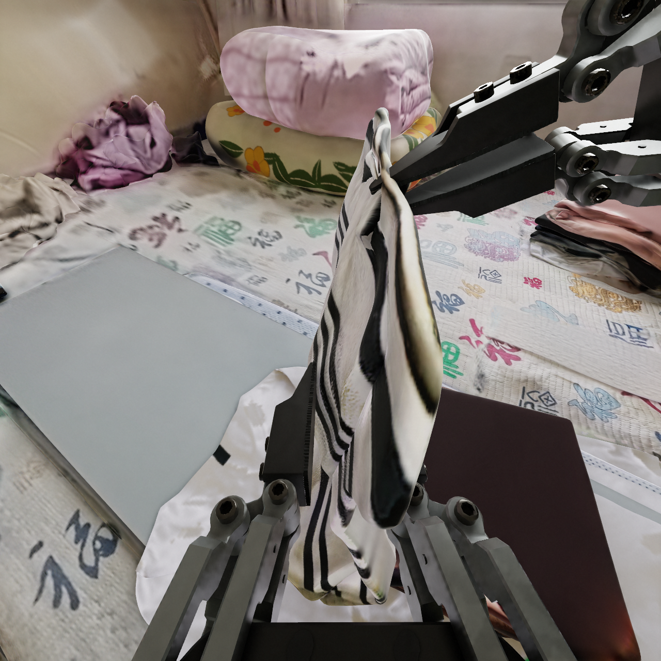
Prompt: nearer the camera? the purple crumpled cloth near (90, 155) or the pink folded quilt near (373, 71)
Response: Comparing the purple crumpled cloth near (90, 155) with the pink folded quilt near (373, 71), the nearer to the camera is the pink folded quilt.

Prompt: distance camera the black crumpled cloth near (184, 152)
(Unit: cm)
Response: From where the picture was taken, the black crumpled cloth near (184, 152) is about 128.4 centimeters away.

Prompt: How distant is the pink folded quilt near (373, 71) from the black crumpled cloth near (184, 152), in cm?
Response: The straight-line distance between the black crumpled cloth near (184, 152) and the pink folded quilt near (373, 71) is 93.0 centimeters.

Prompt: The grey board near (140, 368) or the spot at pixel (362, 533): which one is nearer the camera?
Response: Of the grey board near (140, 368) and the spot at pixel (362, 533), the one in front from the camera's view is the spot at pixel (362, 533).

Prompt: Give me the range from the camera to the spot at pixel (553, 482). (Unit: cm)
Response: The estimated depth of the spot at pixel (553, 482) from the camera is 33.7 centimeters.

